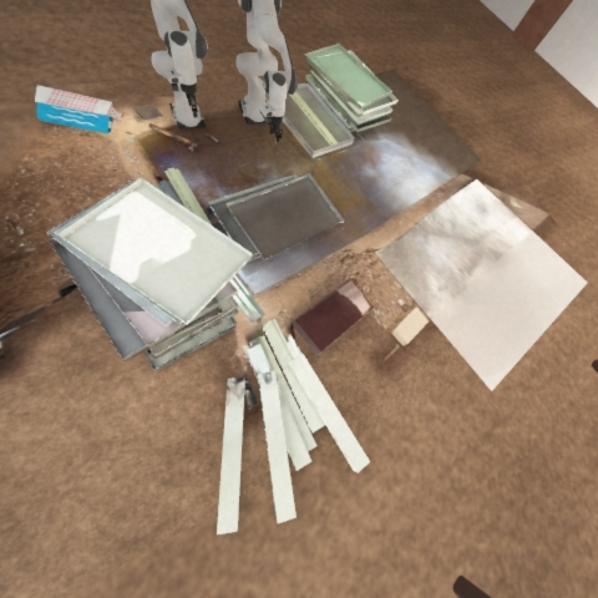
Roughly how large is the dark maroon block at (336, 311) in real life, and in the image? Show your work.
Physical span ≈ 42.7 cm
Edges: (304, 339), (361, 291)
Span in pixels = √((361 - 304)² + (339 - 291)²) = 75 px
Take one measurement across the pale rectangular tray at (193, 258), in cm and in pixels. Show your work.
Physical span ≈ 62.9 cm
Edges: (99, 205), (221, 290)
Span in pixels = √((221 - 99)² + (290 - 205)²) = 149 px
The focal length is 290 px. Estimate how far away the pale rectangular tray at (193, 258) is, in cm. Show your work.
Distance from the camera = focal length · physical span / span in pixels = 290 · 62.9 / 149 = 122.4 cm
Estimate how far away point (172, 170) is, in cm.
174.3
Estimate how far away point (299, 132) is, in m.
2.112
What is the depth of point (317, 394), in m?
1.401
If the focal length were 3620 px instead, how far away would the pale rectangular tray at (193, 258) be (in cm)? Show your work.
Distance from the camera = focal length · physical span / span in pixels = 3620 · 62.9 / 149 = 1528.2 cm
